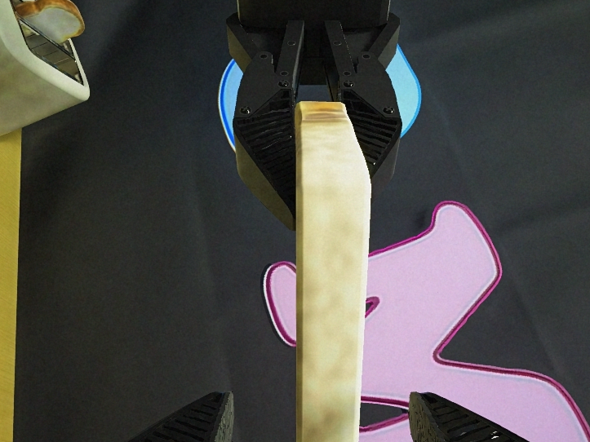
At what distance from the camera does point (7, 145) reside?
2.938 ft

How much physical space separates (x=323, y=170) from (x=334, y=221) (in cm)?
1.3

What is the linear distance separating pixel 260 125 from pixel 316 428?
125mm

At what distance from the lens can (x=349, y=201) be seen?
13.6cm

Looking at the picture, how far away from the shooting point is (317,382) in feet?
0.508

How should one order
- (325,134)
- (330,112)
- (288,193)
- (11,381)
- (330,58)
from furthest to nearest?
(11,381) > (330,58) > (288,193) > (330,112) > (325,134)

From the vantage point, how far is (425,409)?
13.4 centimetres

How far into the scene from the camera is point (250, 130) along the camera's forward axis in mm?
232

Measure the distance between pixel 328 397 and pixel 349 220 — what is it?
5.3 centimetres

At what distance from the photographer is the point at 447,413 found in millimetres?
133

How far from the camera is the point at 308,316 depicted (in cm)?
14.7

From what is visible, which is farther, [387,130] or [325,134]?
[387,130]

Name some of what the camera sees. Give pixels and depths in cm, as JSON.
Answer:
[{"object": "bread slice", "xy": [334, 270], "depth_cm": 14.1}]

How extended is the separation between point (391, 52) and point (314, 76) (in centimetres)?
4.4

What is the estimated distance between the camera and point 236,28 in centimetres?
29.0

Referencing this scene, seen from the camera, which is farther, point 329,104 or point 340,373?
point 329,104

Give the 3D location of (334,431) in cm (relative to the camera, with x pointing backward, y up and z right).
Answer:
(-16.1, -6.0, 1.1)

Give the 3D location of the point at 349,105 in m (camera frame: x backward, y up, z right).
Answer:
(-0.246, 0.050, 0.024)
